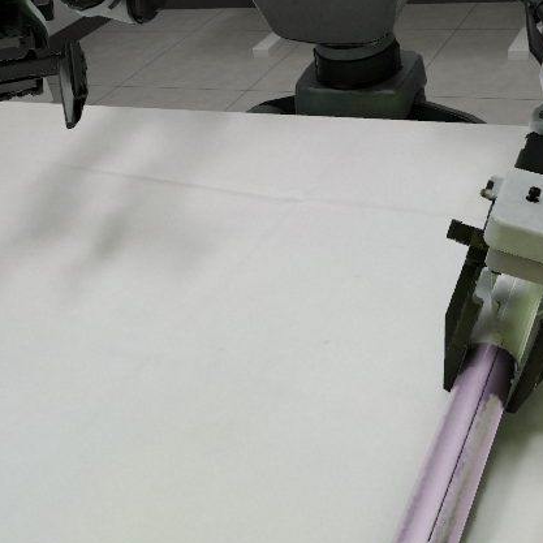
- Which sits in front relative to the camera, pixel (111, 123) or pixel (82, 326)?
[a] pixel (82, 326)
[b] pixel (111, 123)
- a
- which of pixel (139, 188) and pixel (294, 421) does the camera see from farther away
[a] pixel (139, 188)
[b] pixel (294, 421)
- a
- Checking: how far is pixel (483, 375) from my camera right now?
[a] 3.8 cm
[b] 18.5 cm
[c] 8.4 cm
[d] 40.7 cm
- d
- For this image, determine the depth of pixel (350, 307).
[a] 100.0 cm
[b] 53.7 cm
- b
